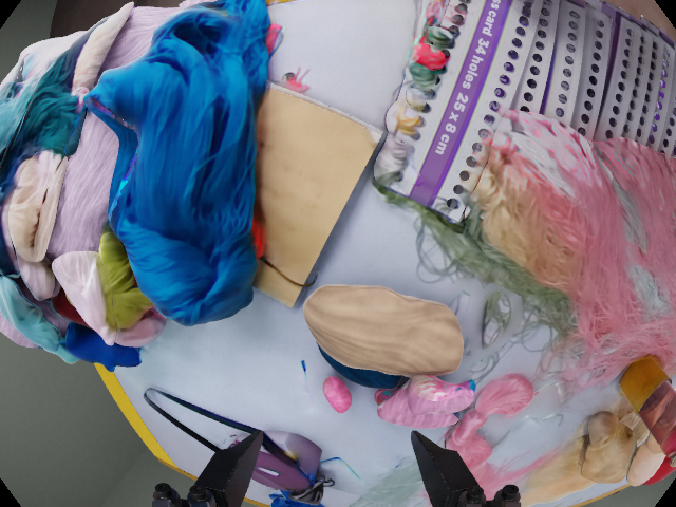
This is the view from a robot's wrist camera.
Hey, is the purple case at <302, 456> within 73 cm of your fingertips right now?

Yes

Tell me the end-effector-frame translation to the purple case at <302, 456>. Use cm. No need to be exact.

6 cm left, 22 cm down, 25 cm forward

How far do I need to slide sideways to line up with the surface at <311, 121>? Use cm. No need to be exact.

2 cm left

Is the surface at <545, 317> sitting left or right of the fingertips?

Right

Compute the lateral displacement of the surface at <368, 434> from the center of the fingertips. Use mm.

48 mm right

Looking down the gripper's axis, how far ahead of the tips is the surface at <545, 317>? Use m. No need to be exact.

Approx. 0.12 m

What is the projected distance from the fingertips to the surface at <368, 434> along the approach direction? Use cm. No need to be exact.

Approx. 25 cm

